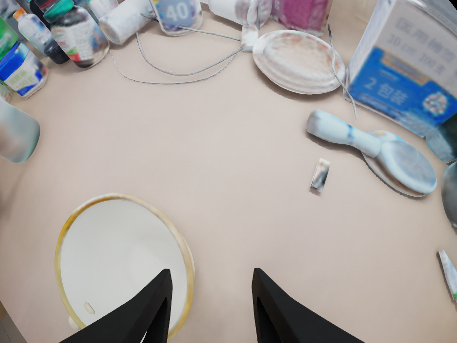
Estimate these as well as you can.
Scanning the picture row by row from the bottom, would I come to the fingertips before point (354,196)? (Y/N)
Y
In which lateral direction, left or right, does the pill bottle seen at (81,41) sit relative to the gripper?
left
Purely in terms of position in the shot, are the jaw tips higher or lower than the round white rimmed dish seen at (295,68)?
lower
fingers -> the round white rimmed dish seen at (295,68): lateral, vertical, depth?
3.3 in right / 5.0 in up / 5.4 in forward
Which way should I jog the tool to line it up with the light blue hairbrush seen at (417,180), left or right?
right
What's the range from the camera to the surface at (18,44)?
7.1 in
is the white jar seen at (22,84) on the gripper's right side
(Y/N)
N
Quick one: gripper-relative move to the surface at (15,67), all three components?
12.0 in left / 7.3 in up / 6.8 in forward
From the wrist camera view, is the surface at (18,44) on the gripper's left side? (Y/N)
Y
